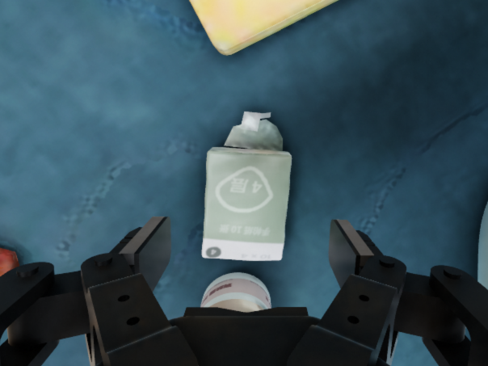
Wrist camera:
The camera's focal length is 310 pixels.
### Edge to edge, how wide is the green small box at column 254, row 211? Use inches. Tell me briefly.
2.2 inches or so.

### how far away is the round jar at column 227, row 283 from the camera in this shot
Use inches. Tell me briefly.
Close to 8.8 inches.

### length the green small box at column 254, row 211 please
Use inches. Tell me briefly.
Maybe 4.0 inches.

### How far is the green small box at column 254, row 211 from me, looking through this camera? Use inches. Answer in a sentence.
I'd estimate 8.3 inches.

